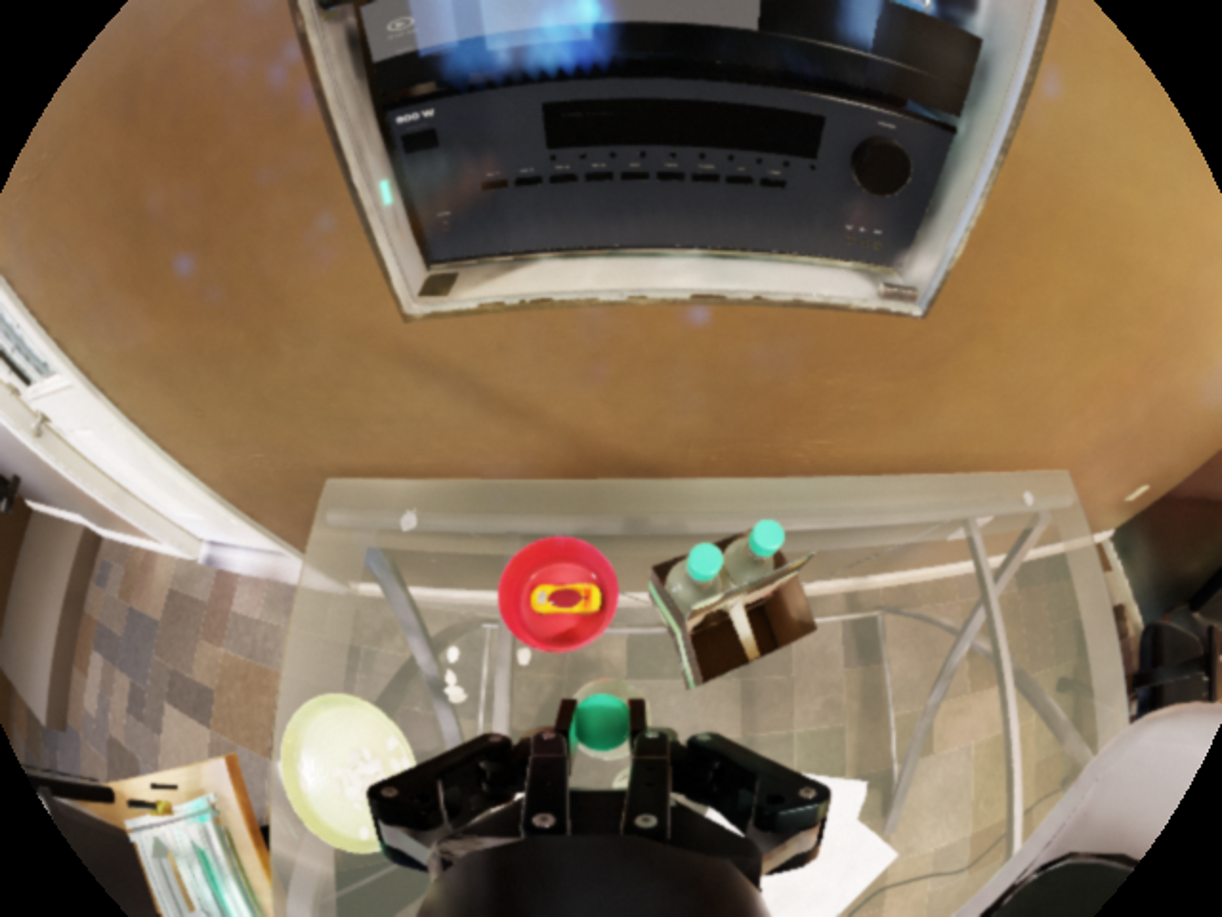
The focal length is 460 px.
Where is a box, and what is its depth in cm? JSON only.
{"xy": [730, 631], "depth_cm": 45.2}
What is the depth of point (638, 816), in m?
0.090
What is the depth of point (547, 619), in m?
0.464
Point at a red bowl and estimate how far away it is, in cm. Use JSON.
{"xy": [568, 554], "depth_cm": 48.7}
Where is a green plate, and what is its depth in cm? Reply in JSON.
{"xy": [319, 728], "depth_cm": 38.7}
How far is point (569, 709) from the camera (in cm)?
17.2
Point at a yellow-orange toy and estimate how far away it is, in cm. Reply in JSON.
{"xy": [554, 600], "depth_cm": 45.7}
